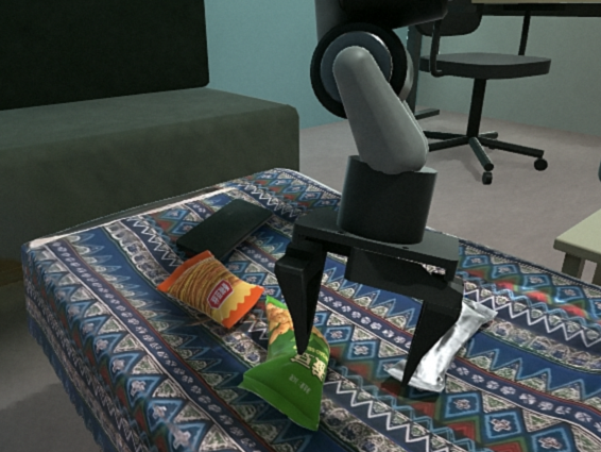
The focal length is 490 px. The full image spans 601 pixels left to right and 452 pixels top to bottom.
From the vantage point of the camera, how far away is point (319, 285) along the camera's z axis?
36.6 centimetres

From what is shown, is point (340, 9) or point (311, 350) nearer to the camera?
point (340, 9)

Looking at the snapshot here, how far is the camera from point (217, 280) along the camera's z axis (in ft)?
1.80

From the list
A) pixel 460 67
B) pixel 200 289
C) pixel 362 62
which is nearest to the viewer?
pixel 362 62

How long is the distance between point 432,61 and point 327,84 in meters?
1.91

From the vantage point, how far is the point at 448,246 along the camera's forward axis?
31.5 centimetres

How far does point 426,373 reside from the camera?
45.1 cm

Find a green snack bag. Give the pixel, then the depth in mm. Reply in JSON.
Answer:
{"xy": [296, 381], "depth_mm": 410}

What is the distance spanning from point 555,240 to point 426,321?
813mm

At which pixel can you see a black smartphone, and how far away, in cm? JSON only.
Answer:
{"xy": [226, 223], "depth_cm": 72.6}

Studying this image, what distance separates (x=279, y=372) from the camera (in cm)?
40.8

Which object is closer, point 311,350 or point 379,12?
point 379,12

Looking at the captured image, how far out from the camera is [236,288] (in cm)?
55.7

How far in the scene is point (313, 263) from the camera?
33.8 centimetres

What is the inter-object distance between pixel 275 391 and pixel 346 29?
0.28 metres

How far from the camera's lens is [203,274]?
0.55 metres

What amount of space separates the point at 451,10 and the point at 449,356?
175.0cm

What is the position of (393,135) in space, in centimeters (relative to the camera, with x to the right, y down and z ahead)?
(5.3, -5.1, 27.9)

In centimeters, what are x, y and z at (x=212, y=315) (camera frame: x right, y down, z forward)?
(-9.5, 9.7, 52.8)
